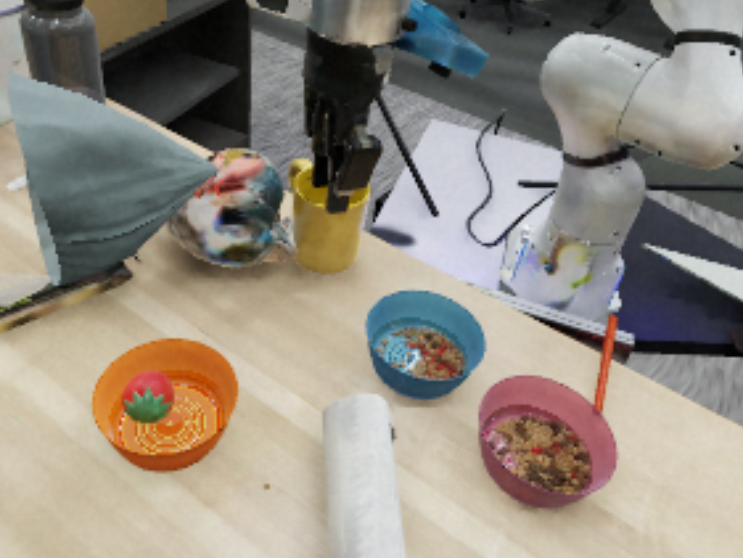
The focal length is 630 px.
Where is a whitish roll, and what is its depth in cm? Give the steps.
Position in the image: (352, 527)
Edge pixels: (328, 502), (399, 498)
Apparent span = √((399 - 328)² + (502 - 498)²) = 71 px
Real span ≈ 5.4 cm
Distance from the camera = focal length × real span / apparent span = 630 × 5.4 / 71 = 47.9 cm
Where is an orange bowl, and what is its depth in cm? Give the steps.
Position in the image: (196, 384)
Edge pixels: (116, 451), (216, 351)
Apparent span = √((216 - 116)² + (451 - 351)²) = 141 px
Real span ≈ 12.2 cm
Distance from the camera = focal length × real span / apparent span = 630 × 12.2 / 141 = 54.5 cm
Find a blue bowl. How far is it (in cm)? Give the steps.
Position in the image: (397, 305)
Edge pixels: (378, 299), (462, 383)
Apparent span = √((462 - 378)² + (383 - 299)²) = 119 px
Real span ≈ 12.2 cm
Distance from the camera = focal length × real span / apparent span = 630 × 12.2 / 119 = 64.6 cm
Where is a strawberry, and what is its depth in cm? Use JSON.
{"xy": [157, 398], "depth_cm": 53.8}
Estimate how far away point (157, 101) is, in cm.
224.5
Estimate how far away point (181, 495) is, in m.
0.515
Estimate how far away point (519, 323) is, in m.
0.715
